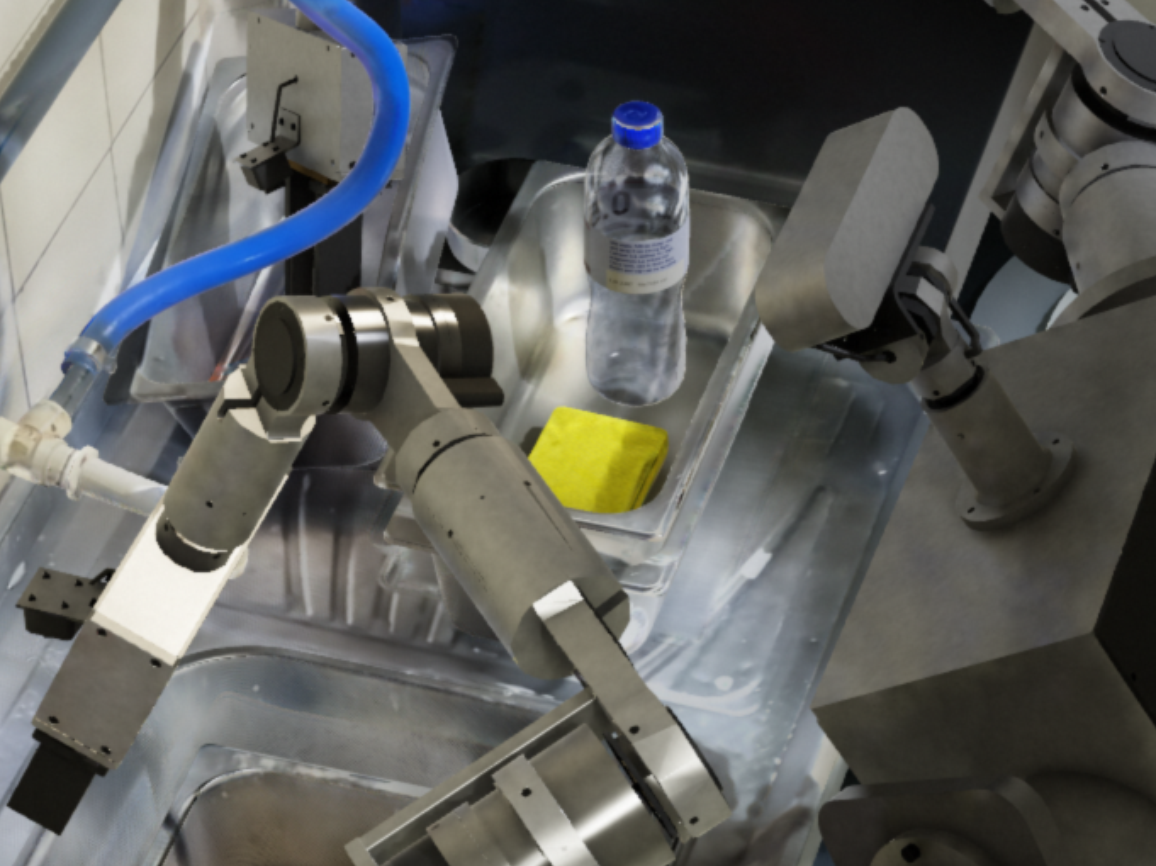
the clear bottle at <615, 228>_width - 6 cm
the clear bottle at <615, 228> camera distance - 251 cm
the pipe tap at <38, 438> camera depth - 221 cm
